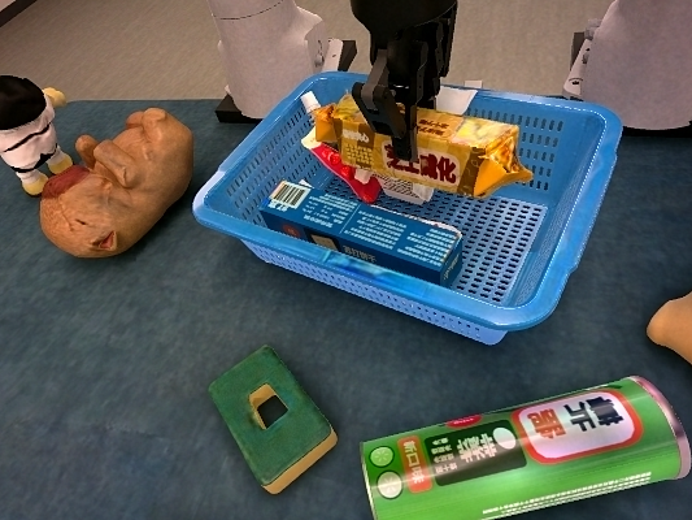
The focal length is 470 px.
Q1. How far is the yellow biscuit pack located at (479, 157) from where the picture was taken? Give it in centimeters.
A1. About 37.8 centimeters.

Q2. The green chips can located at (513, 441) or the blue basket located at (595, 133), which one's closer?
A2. The green chips can.

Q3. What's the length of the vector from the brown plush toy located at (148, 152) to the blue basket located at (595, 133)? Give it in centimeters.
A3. About 47.7 centimeters.

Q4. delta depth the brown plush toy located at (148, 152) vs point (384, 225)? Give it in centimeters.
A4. About 10.8 centimeters.

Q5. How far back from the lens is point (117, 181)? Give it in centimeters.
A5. About 55.2 centimeters.

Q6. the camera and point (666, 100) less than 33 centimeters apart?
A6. Nope.

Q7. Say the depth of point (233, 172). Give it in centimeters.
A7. About 49.4 centimeters.

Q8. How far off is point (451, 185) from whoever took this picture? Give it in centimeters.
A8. About 42.3 centimeters.

